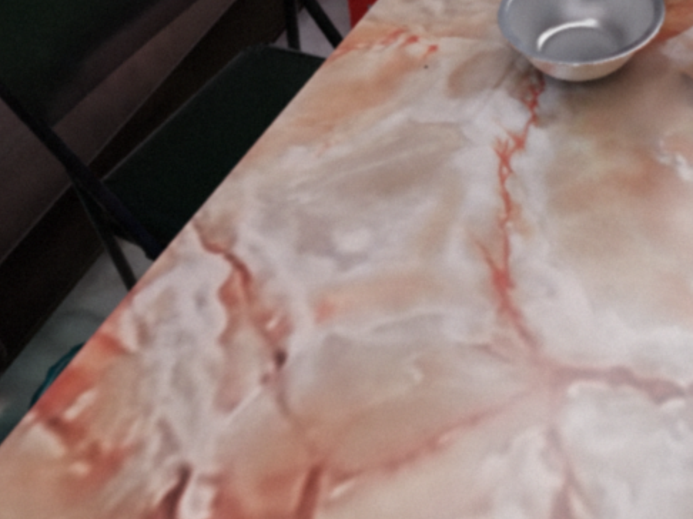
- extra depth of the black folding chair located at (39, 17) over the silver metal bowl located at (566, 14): 33.7 cm.
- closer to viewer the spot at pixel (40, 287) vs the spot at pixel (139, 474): The spot at pixel (139, 474).
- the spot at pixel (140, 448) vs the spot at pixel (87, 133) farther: The spot at pixel (87, 133).
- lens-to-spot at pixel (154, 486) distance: 52.8 cm.
